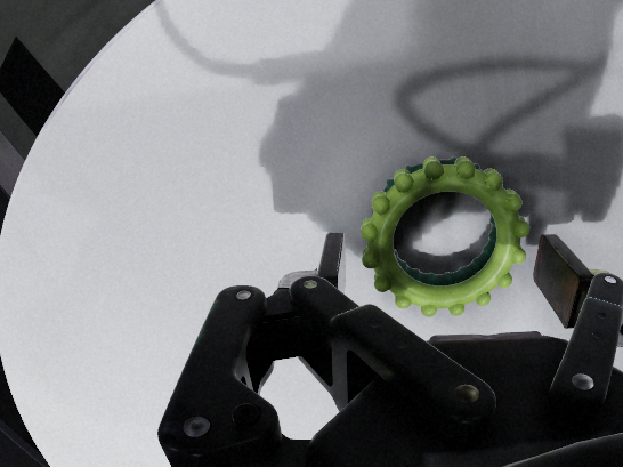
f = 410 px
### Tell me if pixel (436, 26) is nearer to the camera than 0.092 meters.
No

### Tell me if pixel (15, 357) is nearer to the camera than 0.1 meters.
No

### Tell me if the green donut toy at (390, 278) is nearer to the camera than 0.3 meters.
Yes

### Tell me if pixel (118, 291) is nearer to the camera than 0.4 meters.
Yes

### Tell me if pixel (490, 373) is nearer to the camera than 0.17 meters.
Yes

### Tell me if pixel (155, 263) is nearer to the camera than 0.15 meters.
No

